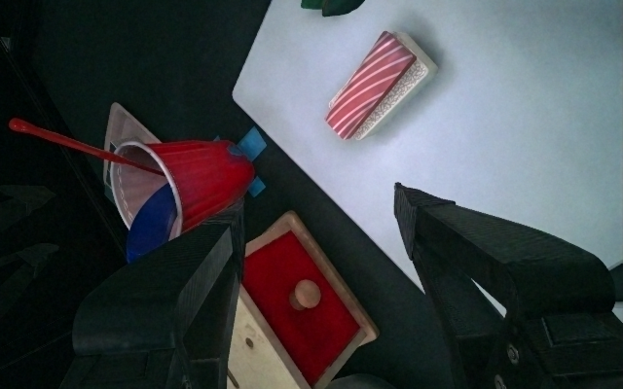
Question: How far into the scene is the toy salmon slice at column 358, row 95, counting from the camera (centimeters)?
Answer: 26.4

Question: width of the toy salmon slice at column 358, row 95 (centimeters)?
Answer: 2.6

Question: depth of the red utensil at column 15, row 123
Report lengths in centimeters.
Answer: 24.2

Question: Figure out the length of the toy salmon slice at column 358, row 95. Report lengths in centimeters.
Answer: 7.5

